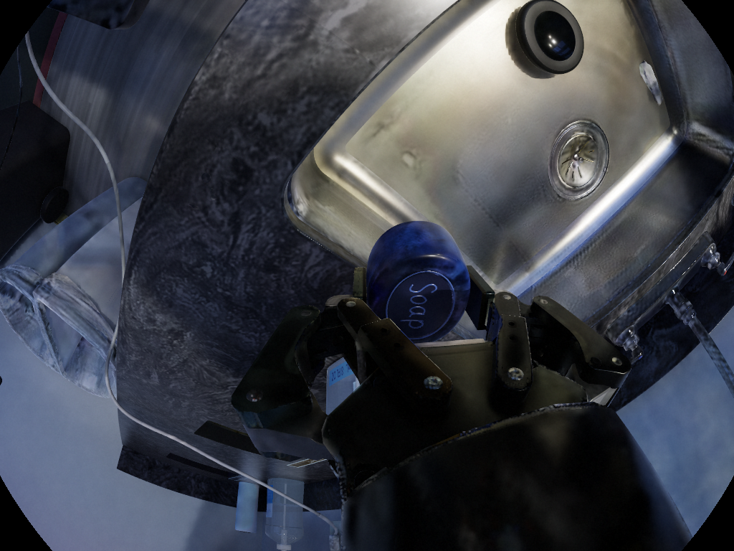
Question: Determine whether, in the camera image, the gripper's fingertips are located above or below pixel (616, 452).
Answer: In the camera image, the gripper's fingertips are above pixel (616, 452).

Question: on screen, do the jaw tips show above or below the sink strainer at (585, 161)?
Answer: The jaw tips appear below the sink strainer at (585, 161) in the image.

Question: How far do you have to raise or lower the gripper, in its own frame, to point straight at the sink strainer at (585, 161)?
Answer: Move 98mm up.

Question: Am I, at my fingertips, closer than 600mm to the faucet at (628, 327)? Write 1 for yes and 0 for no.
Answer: 1

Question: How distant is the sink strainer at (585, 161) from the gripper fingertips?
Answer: About 371mm straight-line.

